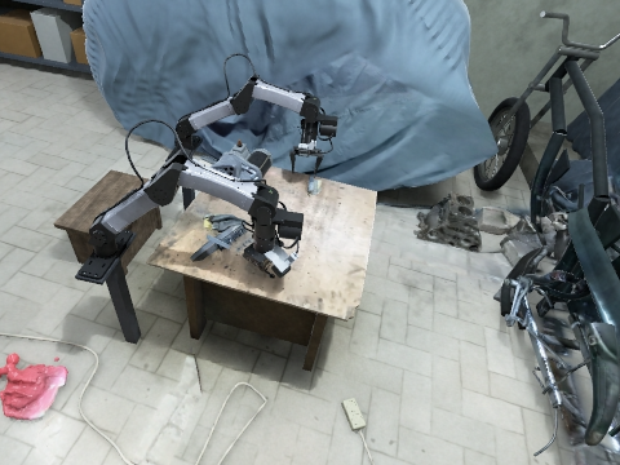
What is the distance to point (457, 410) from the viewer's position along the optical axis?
146.3cm

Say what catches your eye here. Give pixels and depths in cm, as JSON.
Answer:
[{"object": "red plastic bag", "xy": [20, 394], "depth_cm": 119.9}, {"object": "engine block", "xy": [459, 224], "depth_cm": 202.0}]

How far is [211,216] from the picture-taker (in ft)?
4.335

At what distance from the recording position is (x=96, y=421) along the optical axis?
4.042 feet

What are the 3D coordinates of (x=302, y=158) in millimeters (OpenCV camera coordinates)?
(-41, -396, 2087)

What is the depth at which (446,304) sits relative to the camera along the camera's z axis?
5.983 ft

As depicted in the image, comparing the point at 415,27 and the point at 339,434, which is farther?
the point at 415,27

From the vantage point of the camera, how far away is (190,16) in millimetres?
1860

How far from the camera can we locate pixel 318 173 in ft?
7.026

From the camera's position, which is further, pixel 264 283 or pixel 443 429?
pixel 443 429

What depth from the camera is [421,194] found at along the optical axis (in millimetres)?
2433

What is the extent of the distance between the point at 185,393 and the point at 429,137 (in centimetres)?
151.2

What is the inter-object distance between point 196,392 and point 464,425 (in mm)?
955

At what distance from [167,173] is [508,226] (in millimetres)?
1936

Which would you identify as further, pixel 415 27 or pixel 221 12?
pixel 221 12

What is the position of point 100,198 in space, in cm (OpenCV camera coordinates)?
(-90.0, -14.6, 161.9)

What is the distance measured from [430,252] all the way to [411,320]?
47.6cm

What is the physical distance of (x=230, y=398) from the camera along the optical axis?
135.8 cm
